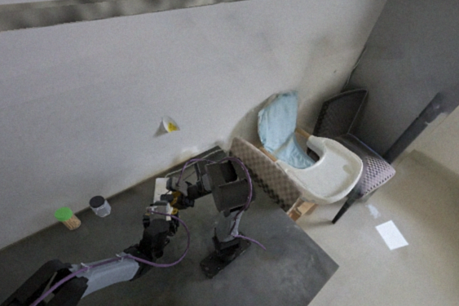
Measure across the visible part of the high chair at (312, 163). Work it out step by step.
Real size: about 67.0 cm
Endpoints: (278, 92), (332, 203)
Apparent size = sqrt((332 - 278)^2 + (203 - 92)^2) = 123 px
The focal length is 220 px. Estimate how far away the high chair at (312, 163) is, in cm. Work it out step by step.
Depth = focal length * real size / apparent size = 220 * 67.0 / 123 = 119.8 cm
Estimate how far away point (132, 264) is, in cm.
57.5
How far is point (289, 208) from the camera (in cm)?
103.4
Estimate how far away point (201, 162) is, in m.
0.821
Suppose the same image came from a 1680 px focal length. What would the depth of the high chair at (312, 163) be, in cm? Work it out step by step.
Depth = focal length * real size / apparent size = 1680 * 67.0 / 123 = 915.1 cm
